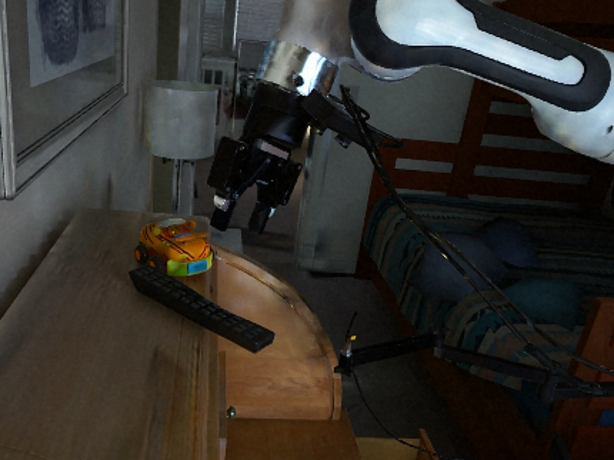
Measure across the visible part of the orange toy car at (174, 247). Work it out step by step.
Physical span ≈ 11.0 cm
Opposite edges: (135, 247), (209, 247)
Span in pixels = 209 - 135 = 74 px
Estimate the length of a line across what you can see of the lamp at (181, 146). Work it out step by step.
Physical span ≈ 24.1 cm
Opposite edges: (144, 144), (213, 149)
Span in pixels = √((213 - 144)² + (149 - 144)²) = 69 px
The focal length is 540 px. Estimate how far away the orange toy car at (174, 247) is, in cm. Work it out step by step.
Distance from the camera = focal length × physical span / span in pixels = 540 × 11.0 / 74 = 80.3 cm
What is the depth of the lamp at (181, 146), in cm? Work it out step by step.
Distance from the camera = focal length × physical span / span in pixels = 540 × 24.1 / 69 = 188.6 cm
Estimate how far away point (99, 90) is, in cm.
118.4
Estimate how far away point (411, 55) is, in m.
0.501
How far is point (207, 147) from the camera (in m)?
1.890
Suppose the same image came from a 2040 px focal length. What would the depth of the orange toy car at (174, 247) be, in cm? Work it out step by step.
Distance from the camera = focal length × physical span / span in pixels = 2040 × 11.0 / 74 = 303.2 cm
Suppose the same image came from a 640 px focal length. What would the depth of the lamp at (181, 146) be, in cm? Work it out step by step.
Distance from the camera = focal length × physical span / span in pixels = 640 × 24.1 / 69 = 223.5 cm
